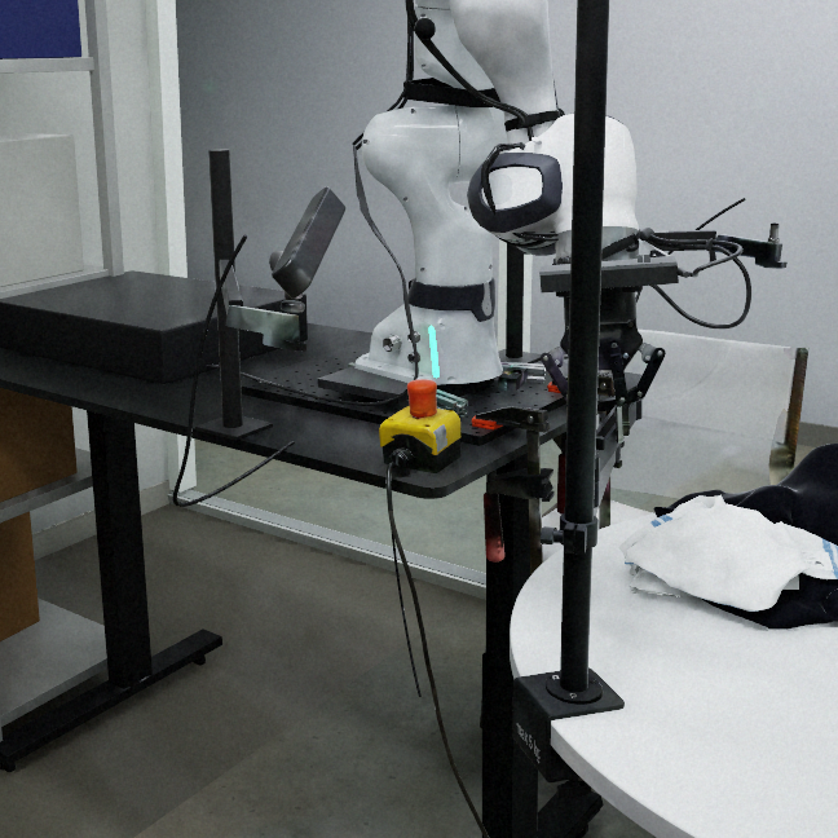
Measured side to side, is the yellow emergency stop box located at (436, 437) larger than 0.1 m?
no

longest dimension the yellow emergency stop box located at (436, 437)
around 0.10 m

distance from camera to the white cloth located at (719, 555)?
Around 1.32 m.

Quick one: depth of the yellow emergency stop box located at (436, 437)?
1.37 m, roughly.

